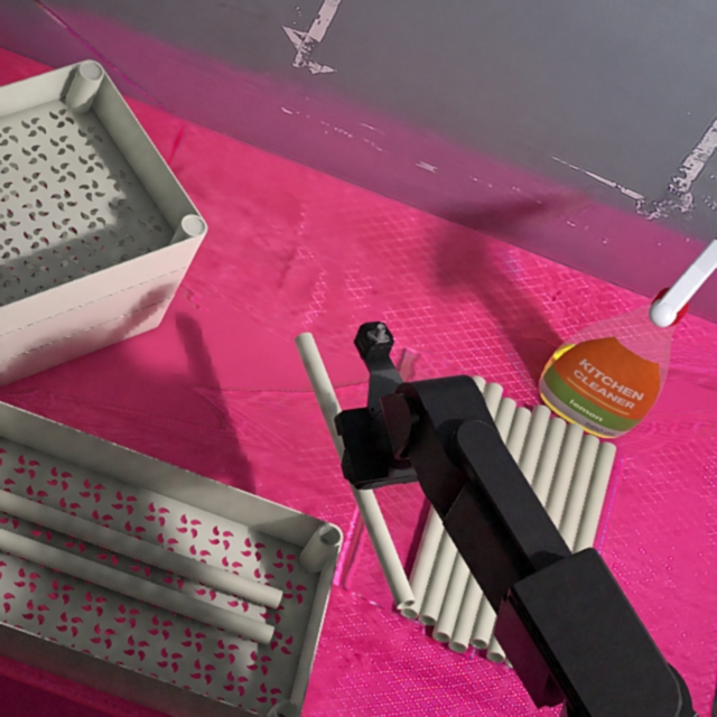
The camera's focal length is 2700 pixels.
Q: How far away does the white container at column 152, row 185 sit from the point where this was shot?
A: Approximately 2.51 meters.
Q: Please tell me the depth of the white plastic tube at column 370, row 510 as seen from the camera.
A: Approximately 2.41 meters.
Q: The white perforated tray at column 268, row 530 — depth?
A: Approximately 2.49 meters.
Q: What is the true 3D distance from the spray bottle at column 616, row 374 to the white perforated tray at column 268, row 530?
A: Approximately 0.38 meters.
Q: Work out how far the spray bottle at column 616, row 374 is from the camera's viewpoint.
A: Approximately 2.60 meters.
Q: Find the distance between the point at column 73, row 251 and the camera.
A: Approximately 2.46 meters.
Q: Distance from the white container at column 152, row 185 to the point at column 73, row 251?
A: Approximately 0.11 meters.
